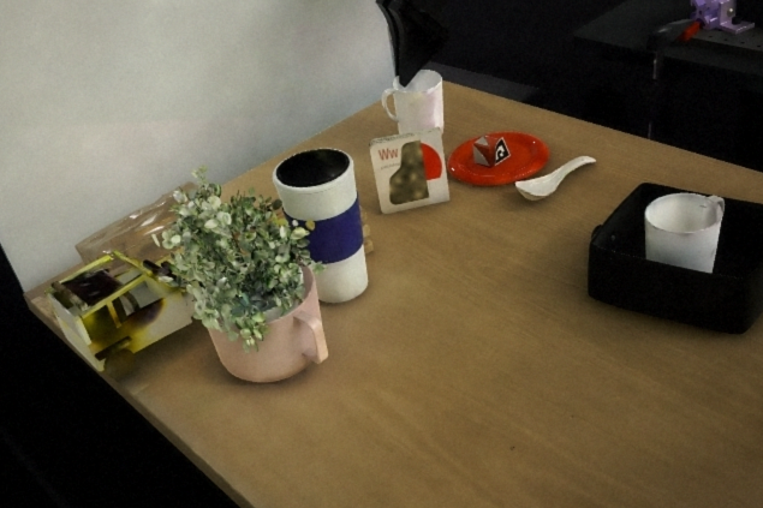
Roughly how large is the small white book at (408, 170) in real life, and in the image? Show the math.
Actual size ≈ 9.0 cm
Edges: (374, 177), (445, 163)
Size in pixels = √((445 - 374)² + (177 - 163)²) = 72 px
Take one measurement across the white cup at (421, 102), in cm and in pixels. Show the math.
Actual size ≈ 8.4 cm
Edges: (382, 102), (443, 102)
Size in pixels = 443 - 382 = 61 px
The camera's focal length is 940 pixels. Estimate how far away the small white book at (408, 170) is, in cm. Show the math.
Distance from the camera = focal length · actual size / size in pixels = 940 · 9.0 / 72 = 117.5 cm
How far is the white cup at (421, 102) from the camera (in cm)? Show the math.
Distance from the camera = focal length · actual size / size in pixels = 940 · 8.4 / 61 = 129.4 cm
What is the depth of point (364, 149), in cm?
137.6
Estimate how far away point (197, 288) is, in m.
0.892
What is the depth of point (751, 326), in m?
0.923
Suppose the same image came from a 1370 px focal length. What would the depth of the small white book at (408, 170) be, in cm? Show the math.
Distance from the camera = focal length · actual size / size in pixels = 1370 · 9.0 / 72 = 171.2 cm
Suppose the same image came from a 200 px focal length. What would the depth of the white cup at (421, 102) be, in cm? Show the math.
Distance from the camera = focal length · actual size / size in pixels = 200 · 8.4 / 61 = 27.5 cm
